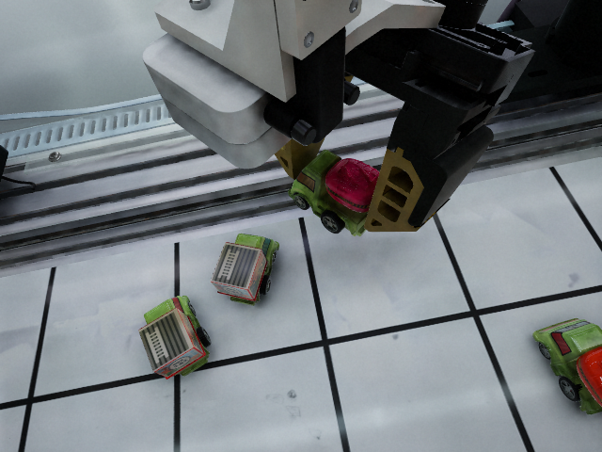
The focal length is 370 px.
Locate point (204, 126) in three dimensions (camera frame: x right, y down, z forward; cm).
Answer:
(-2.7, -2.8, 10.5)

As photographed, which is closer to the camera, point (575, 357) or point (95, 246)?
point (575, 357)

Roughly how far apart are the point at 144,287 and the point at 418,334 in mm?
197

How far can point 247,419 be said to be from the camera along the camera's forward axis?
0.225m

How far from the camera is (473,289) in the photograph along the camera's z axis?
0.249m

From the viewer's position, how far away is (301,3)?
6.4 cm

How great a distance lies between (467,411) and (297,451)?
0.102 m

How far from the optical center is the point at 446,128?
0.393 ft

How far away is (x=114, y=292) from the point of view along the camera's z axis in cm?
27.6

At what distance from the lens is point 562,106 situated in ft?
1.072

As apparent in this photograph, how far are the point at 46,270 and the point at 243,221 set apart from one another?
15.8cm

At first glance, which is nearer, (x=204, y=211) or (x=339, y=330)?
(x=339, y=330)

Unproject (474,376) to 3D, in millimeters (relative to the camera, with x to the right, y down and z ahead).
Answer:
(105, 91, 224)

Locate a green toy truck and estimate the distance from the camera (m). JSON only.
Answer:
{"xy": [338, 208], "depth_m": 0.197}

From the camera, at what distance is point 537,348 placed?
0.745ft

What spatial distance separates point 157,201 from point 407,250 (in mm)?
208

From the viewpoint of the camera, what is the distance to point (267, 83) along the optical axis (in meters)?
0.086

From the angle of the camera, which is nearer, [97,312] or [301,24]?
[301,24]
